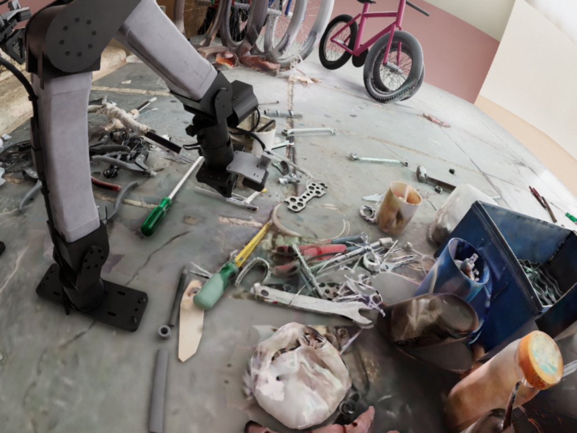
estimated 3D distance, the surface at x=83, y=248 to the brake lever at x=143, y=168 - 14.7 inches.
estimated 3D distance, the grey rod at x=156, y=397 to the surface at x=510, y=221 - 31.8 inches.
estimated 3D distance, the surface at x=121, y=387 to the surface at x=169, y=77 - 16.3 inches.
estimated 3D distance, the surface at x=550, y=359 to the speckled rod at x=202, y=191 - 28.3 inches.
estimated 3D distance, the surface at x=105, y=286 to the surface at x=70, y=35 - 14.3 inches.
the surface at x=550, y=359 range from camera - 10.0 inches.
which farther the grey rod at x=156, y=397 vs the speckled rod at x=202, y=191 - The speckled rod.
